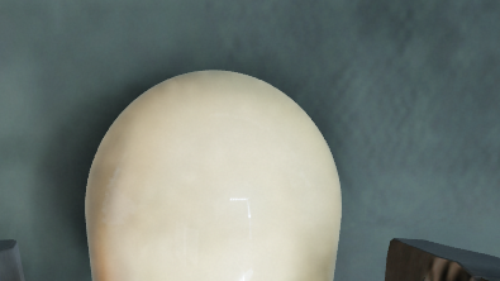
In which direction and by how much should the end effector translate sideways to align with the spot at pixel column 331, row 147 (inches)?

right 1.0

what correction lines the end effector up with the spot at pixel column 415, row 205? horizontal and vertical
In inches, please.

right 1.7, up 0.2

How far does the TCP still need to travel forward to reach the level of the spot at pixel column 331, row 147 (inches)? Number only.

0.8

